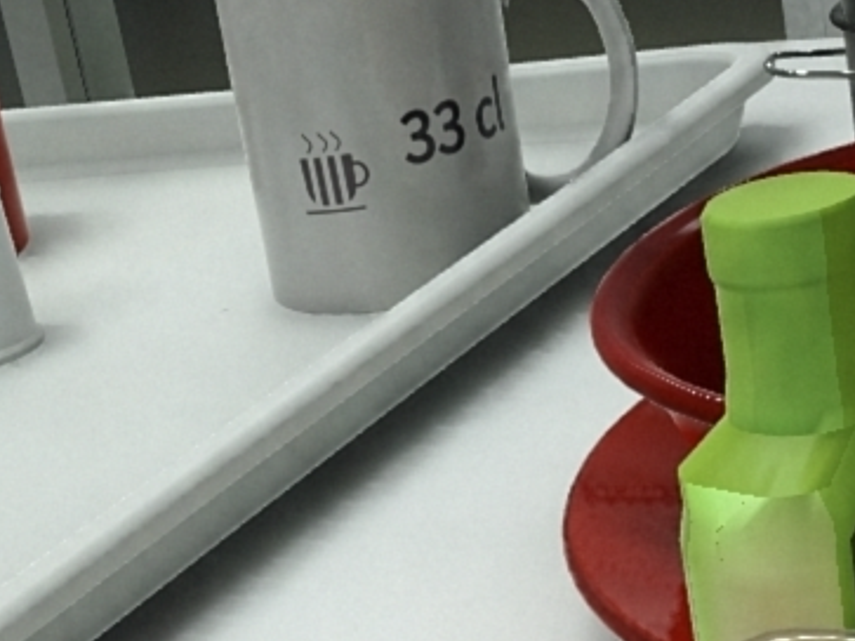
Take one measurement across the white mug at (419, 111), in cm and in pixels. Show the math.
Actual size: about 12.2 cm
Edges: (242, 146), (638, 69)
Apparent size = sqrt((638 - 242)^2 + (146 - 69)^2) = 403 px
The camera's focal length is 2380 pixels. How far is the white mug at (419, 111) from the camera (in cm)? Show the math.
Distance = focal length * actual size / apparent size = 2380 * 12.2 / 403 = 72.0 cm
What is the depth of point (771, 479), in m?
0.306
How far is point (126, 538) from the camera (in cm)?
50.5
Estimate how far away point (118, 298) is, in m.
0.765
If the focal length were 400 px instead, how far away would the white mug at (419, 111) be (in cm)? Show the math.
Distance = focal length * actual size / apparent size = 400 * 12.2 / 403 = 12.1 cm
